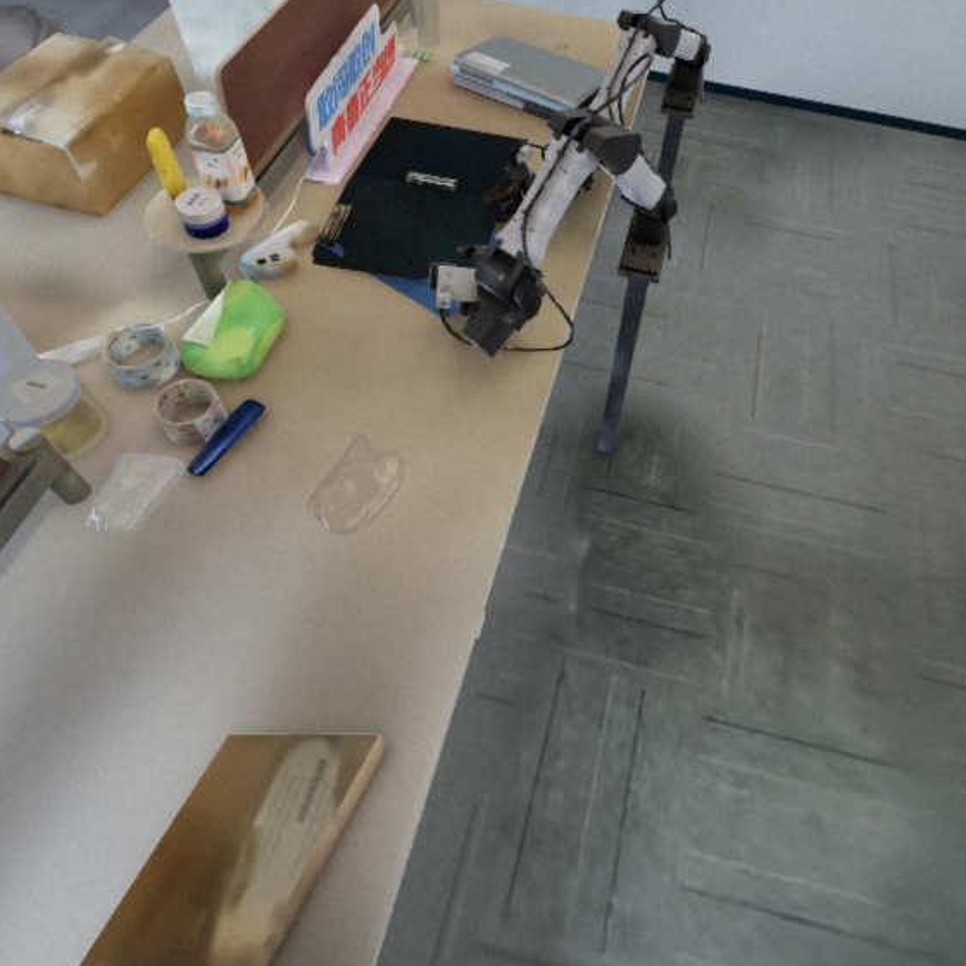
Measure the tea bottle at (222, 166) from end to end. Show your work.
Real span ≈ 15.0 cm
Edge pixels: (206, 117), (237, 210)
Span in pixels = √((237 - 206)² + (210 - 117)²) = 98 px
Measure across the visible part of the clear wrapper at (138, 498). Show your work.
Real span ≈ 7.5 cm
Edge pixels: (110, 477), (154, 510)
Span in pixels = √((154 - 110)² + (510 - 477)²) = 55 px
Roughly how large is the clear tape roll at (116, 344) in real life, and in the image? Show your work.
Real span ≈ 11.1 cm
Edge pixels: (124, 326), (158, 385)
Span in pixels = √((158 - 124)² + (385 - 326)²) = 68 px
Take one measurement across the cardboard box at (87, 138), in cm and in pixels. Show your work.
Real span ≈ 32.0 cm
Edge pixels: (27, 55), (127, 193)
Span in pixels = √((127 - 27)² + (193 - 55)²) = 170 px
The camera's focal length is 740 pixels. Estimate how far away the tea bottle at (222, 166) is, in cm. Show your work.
Depth = focal length · real span / span in pixels = 740 · 15.0 / 98 = 113.3 cm
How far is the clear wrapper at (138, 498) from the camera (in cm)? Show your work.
Depth = focal length · real span / span in pixels = 740 · 7.5 / 55 = 100.9 cm
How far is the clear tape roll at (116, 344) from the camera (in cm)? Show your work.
Depth = focal length · real span / span in pixels = 740 · 11.1 / 68 = 120.8 cm
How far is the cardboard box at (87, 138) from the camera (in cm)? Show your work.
Depth = focal length · real span / span in pixels = 740 · 32.0 / 170 = 139.3 cm
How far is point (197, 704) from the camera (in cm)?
88.4
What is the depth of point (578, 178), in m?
1.039
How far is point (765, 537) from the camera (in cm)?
191.8
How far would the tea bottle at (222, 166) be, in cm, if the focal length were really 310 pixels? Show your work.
Depth = focal length · real span / span in pixels = 310 · 15.0 / 98 = 47.4 cm
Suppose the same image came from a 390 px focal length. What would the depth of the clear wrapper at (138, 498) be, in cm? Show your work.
Depth = focal length · real span / span in pixels = 390 · 7.5 / 55 = 53.2 cm
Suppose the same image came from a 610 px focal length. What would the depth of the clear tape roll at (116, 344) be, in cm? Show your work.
Depth = focal length · real span / span in pixels = 610 · 11.1 / 68 = 99.6 cm
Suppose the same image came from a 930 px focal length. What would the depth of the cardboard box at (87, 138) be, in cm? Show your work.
Depth = focal length · real span / span in pixels = 930 · 32.0 / 170 = 175.1 cm
